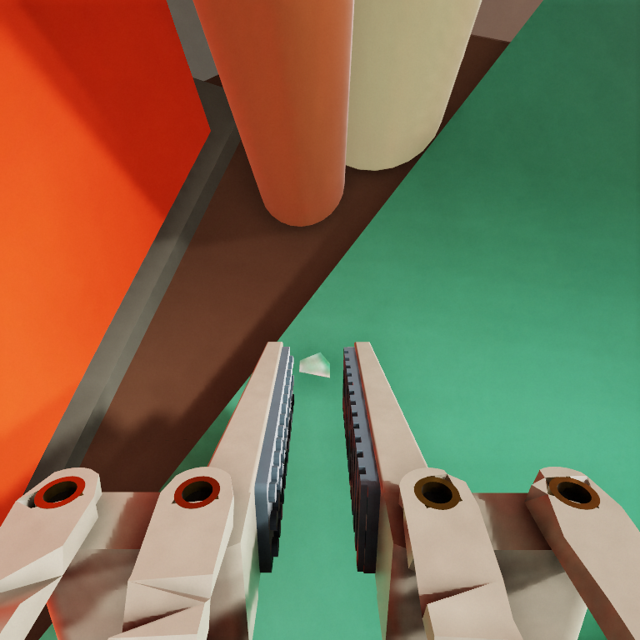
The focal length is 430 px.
the long orange cylinder seen at [281, 119] distance from viewpoint (inches) = 4.7
camera range gap the small white scrap seen at [312, 367] over the point at [563, 580] (inches) = 3.5
more remote of the point at [395, 10] and the point at [312, 157] = point at [312, 157]
nearer to lens (the point at [236, 451] / the point at [412, 7]) = point at [236, 451]
distance between the small white scrap seen at [312, 367] and the long orange cylinder seen at [281, 119] (inches) = 3.0
the point at [79, 472] distance from viewpoint (inches) = 2.4
camera-to-point at [388, 496] distance (inches) = 2.5
